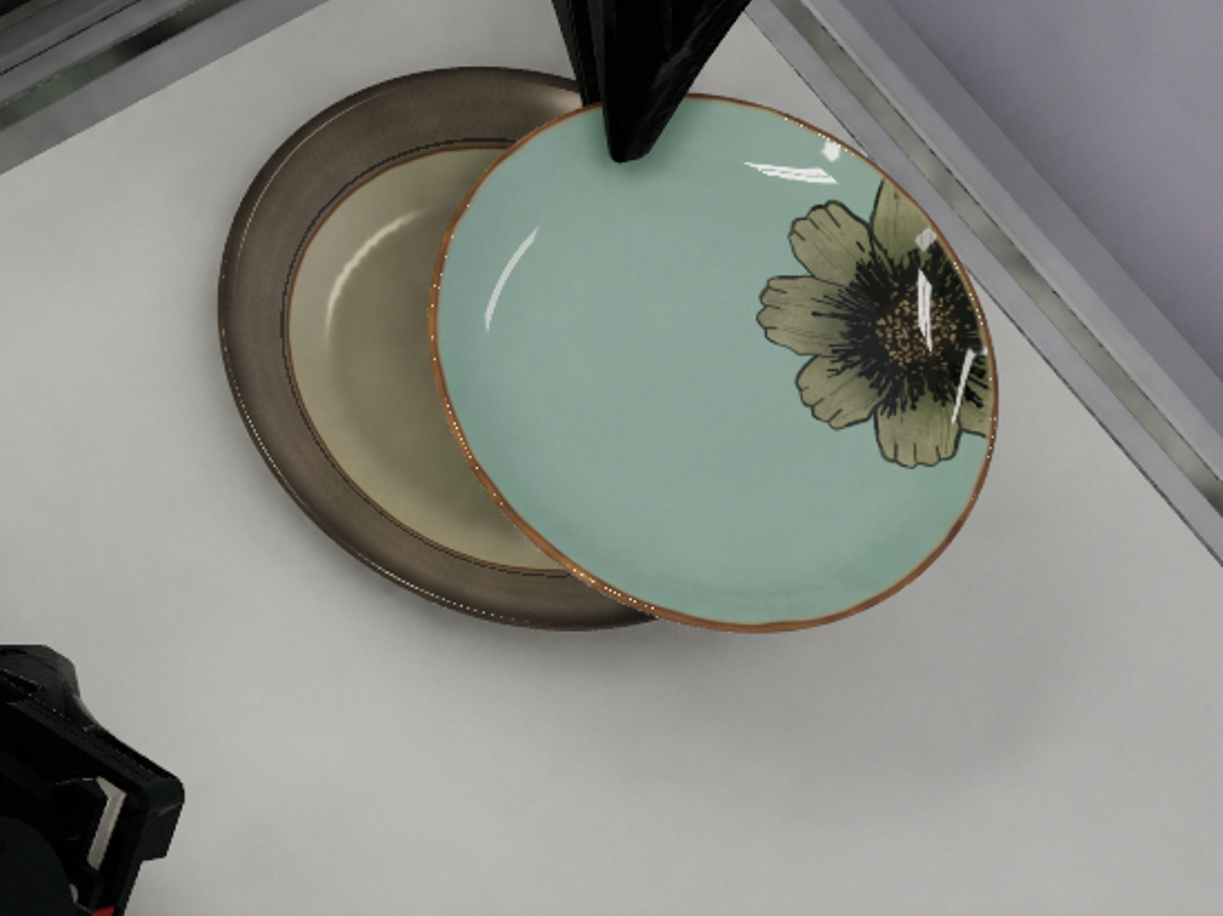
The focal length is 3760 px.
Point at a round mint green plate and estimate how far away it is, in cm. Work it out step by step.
Location: (728, 279)
Endpoints: (504, 153), (922, 571)
Span in pixels = √((922 − 504)² + (571 − 153)²) = 591 px
True span ≈ 19.8 cm
Depth = focal length × true span / span in pixels = 3760 × 19.8 / 591 = 126.0 cm
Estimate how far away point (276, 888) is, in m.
1.240
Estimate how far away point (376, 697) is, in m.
1.283
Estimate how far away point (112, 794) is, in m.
0.907
